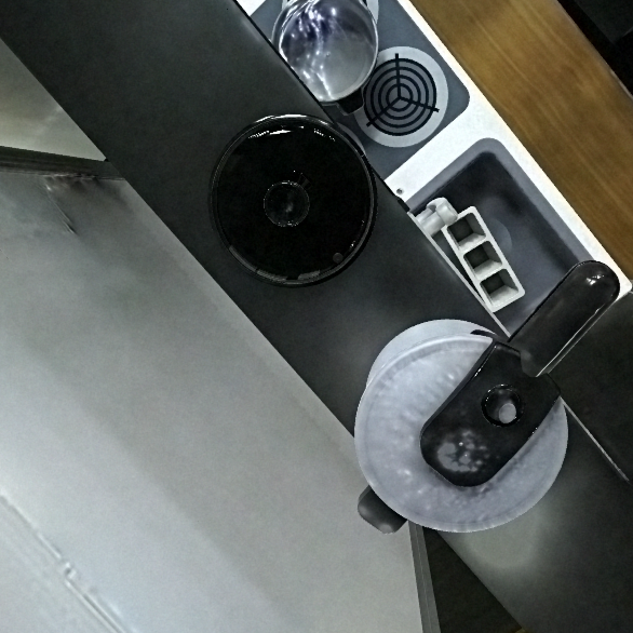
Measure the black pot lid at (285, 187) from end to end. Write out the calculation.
Real size ≈ 12.1 cm
Endpoints: (253, 122), (331, 278)
Size in pixels = √((331 - 253)² + (278 - 122)²) = 174 px
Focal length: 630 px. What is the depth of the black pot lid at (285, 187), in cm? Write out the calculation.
Distance from the camera = focal length × real size / size in pixels = 630 × 12.1 / 174 = 43.8 cm
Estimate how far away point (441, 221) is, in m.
0.485
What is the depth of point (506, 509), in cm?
39.6
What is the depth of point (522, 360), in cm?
36.6
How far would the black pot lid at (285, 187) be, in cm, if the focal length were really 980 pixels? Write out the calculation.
Distance from the camera = focal length × real size / size in pixels = 980 × 12.1 / 174 = 68.1 cm
